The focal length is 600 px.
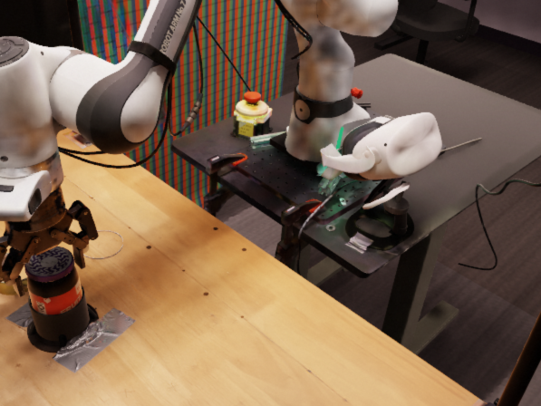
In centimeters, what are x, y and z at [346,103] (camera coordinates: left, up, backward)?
(-15.7, 20.5, -123.8)

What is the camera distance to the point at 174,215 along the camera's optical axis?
115.8 cm

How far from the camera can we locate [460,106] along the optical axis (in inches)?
64.92

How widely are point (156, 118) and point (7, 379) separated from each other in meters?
0.437

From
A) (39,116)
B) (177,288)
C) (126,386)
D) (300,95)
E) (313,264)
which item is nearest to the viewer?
(39,116)

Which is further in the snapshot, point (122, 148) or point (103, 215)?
point (103, 215)

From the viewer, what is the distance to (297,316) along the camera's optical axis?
963 mm

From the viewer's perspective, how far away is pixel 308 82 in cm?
120.6

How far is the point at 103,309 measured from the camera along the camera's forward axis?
95.0 cm

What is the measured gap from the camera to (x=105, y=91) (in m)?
0.661

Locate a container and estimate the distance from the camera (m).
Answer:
(52, 299), 0.833 m

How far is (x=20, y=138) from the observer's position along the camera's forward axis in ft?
2.208

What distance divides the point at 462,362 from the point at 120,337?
1440mm

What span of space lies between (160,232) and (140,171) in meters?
0.214

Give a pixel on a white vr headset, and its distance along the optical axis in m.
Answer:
[401,157], 1.050 m

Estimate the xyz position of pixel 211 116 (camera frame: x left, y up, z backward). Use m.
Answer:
(0.212, 0.311, -2.143)

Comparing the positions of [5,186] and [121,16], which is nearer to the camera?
[5,186]

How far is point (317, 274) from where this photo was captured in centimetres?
216.4

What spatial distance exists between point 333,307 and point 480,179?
56.9 cm
